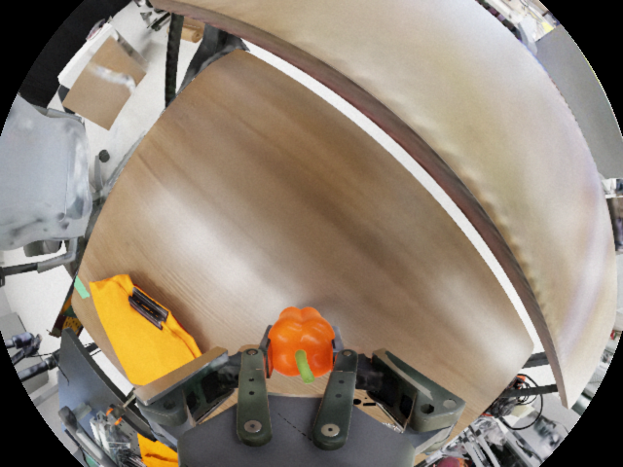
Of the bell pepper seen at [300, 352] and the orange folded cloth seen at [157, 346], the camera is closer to the bell pepper.
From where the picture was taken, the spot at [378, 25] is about 62 mm away.
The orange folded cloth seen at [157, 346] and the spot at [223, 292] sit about 108 mm from each other.
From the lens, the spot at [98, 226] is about 193 mm away.
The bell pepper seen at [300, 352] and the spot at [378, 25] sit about 176 mm from each other.
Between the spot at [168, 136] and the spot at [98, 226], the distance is 149 mm.
